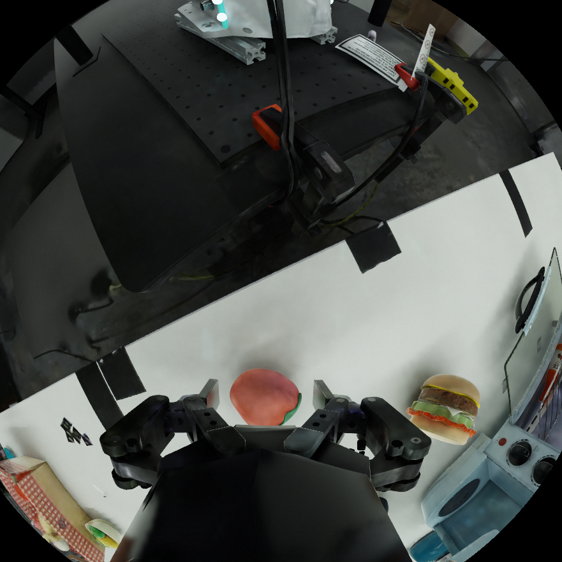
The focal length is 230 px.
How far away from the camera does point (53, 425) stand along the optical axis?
17.3 cm

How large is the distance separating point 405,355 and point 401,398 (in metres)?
0.049

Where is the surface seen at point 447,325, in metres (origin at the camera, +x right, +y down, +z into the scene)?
(0.184, 0.046, 0.205)

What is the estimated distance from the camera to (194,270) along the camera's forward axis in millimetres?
948

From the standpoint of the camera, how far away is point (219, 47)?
6.93 inches

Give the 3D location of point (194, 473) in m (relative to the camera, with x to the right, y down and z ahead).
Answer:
(-0.020, 0.046, 0.038)

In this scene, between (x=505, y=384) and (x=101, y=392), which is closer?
(x=101, y=392)

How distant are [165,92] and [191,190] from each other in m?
0.139

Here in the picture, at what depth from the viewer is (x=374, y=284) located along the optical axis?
20.2 centimetres

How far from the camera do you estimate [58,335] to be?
0.887m

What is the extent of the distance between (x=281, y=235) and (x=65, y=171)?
1.529 meters

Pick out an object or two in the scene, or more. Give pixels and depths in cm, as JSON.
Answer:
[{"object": "toy fruit", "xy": [260, 400], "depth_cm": 14.9}, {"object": "toy hamburger", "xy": [440, 394], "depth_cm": 15.6}]

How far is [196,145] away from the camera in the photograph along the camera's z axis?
0.186 meters

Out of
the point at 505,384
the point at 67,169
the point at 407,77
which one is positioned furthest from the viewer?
the point at 67,169

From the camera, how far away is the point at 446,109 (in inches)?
6.79

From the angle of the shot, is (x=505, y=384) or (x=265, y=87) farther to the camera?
(x=505, y=384)

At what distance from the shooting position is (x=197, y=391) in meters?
0.190

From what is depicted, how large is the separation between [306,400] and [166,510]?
189 mm
